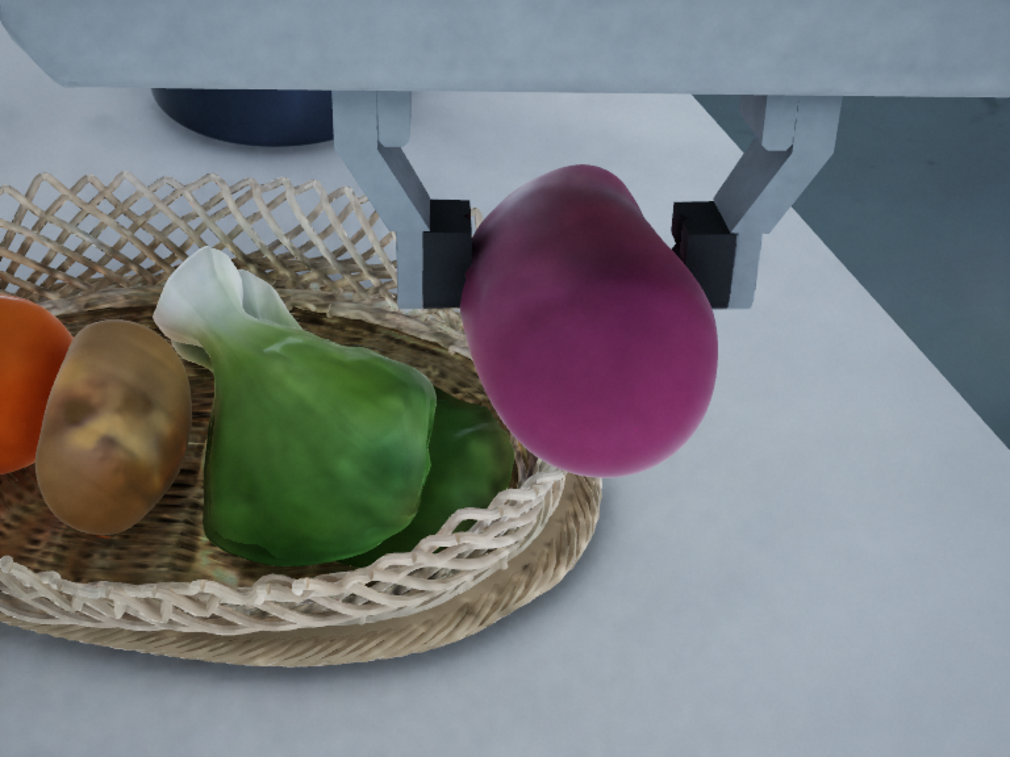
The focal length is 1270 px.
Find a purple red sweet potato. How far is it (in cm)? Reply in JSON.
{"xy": [617, 401], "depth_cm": 20.9}
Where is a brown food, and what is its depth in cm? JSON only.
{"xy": [108, 443], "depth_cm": 45.4}
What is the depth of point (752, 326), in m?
0.612
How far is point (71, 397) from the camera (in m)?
0.455
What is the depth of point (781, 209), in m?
0.242
